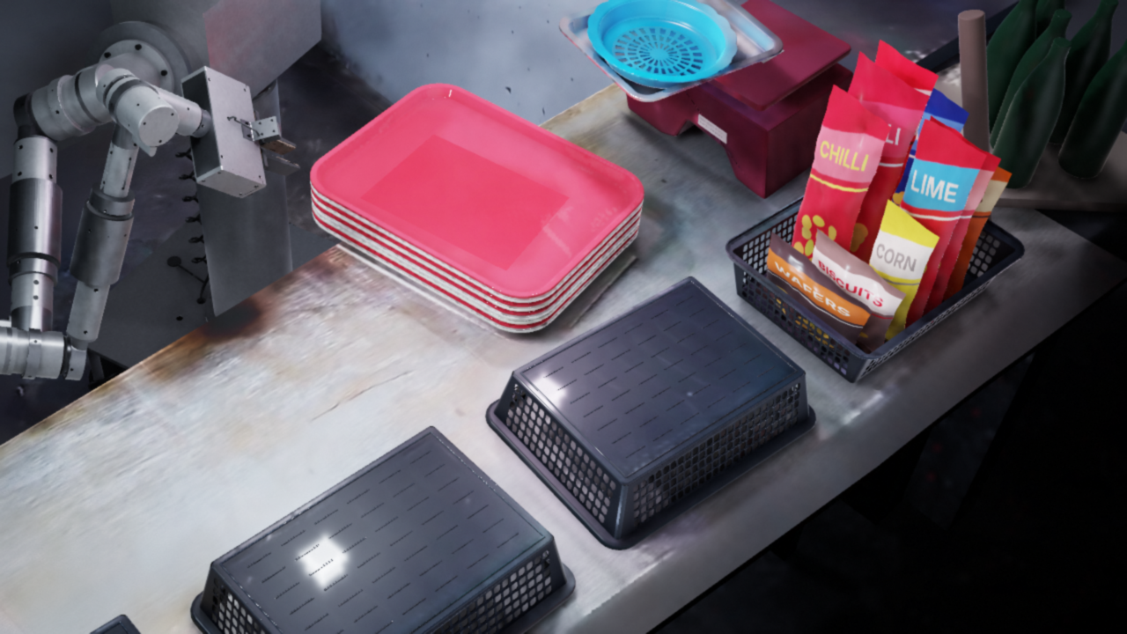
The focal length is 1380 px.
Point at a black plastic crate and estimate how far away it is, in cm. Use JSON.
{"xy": [632, 390], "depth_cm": 184.4}
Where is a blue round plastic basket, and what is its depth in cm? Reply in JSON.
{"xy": [612, 20], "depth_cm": 212.3}
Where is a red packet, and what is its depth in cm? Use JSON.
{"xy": [844, 151], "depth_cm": 195.3}
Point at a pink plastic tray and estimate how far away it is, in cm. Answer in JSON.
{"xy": [518, 236], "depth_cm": 206.7}
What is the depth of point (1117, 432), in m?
3.06
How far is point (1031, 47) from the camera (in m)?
2.27
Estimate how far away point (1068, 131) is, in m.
2.36
